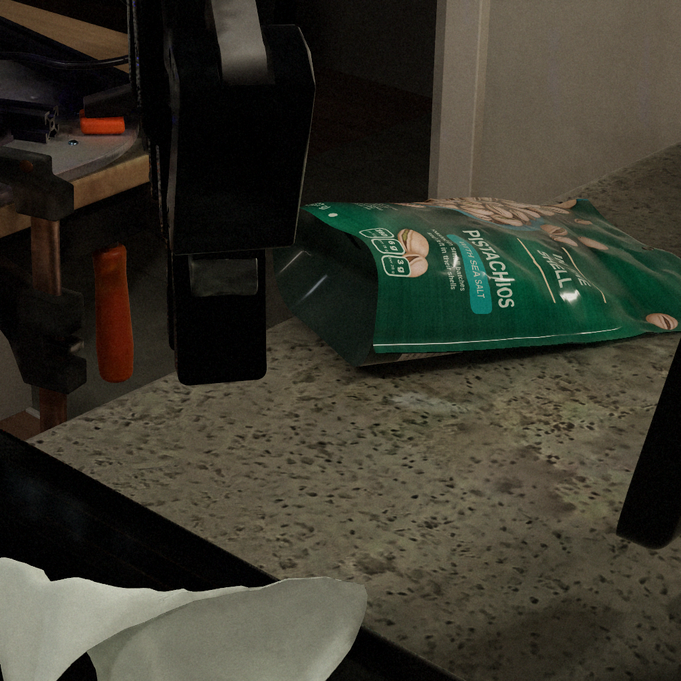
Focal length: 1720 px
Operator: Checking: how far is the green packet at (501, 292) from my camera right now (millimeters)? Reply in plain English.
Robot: Roughly 768mm.
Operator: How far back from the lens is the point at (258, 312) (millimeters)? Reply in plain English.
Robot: It's 414mm away.
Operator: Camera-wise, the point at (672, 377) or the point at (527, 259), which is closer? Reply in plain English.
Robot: The point at (672, 377) is nearer the lens.
